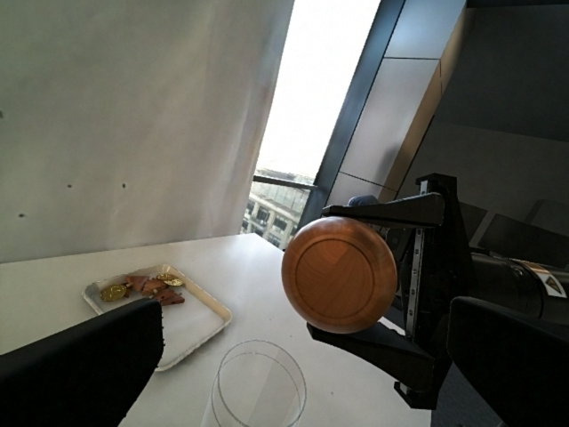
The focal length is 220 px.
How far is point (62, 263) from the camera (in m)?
0.464
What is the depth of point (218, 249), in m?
0.732
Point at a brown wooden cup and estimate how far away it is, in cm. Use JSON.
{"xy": [329, 291], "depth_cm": 12.7}
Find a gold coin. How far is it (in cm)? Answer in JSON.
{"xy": [113, 289], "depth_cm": 42.8}
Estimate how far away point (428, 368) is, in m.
0.135
